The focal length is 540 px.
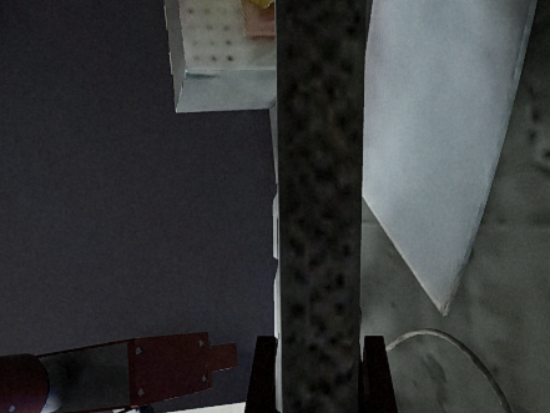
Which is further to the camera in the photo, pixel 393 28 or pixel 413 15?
pixel 393 28

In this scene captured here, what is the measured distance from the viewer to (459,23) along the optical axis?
252mm

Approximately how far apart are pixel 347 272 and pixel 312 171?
17 mm

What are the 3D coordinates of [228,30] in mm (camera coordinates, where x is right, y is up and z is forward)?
(-50, 193, 587)

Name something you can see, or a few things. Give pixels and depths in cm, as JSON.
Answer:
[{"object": "cable", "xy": [450, 338], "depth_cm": 29.5}, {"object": "white paper sheet", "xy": [432, 65], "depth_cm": 28.4}]

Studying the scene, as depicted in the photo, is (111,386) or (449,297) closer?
(449,297)

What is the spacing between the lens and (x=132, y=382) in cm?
36.9

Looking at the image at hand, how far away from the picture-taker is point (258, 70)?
0.59 m

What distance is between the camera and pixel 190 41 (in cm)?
58.2

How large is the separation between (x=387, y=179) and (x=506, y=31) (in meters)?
0.16

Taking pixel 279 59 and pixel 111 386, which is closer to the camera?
pixel 279 59

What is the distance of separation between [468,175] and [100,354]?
0.28 metres

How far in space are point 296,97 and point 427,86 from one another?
0.23 m

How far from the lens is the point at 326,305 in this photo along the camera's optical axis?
3.45 inches

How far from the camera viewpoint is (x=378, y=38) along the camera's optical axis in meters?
0.36

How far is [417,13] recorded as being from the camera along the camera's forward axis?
29.6cm

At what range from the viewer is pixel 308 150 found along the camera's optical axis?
8.4 centimetres

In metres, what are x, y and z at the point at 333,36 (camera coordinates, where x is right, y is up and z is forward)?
(0.009, 0.026, 0.082)
